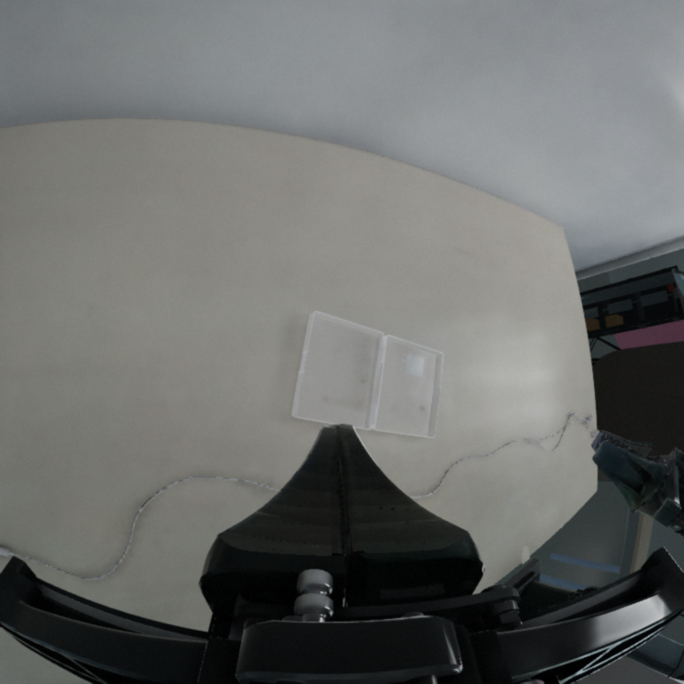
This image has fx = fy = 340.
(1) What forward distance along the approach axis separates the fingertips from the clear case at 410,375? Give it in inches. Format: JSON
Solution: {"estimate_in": 10.5}
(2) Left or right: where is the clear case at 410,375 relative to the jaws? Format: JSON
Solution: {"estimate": "right"}
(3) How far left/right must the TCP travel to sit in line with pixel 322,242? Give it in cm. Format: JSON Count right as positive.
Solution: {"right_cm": -1.1}
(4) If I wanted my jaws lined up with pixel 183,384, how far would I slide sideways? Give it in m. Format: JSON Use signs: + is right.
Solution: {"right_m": -0.135}
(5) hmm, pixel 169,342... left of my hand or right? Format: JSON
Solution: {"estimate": "left"}
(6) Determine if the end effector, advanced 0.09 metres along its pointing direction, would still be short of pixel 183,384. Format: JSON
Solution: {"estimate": true}
